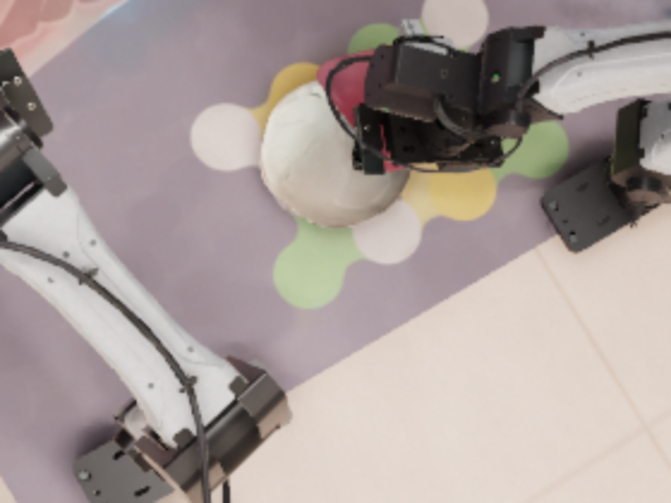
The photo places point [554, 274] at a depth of 5.0 feet.
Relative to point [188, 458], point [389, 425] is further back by 1.6 feet.
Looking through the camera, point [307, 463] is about 4.8 feet away.
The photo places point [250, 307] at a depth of 4.9 feet.
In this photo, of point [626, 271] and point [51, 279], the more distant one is point [626, 271].
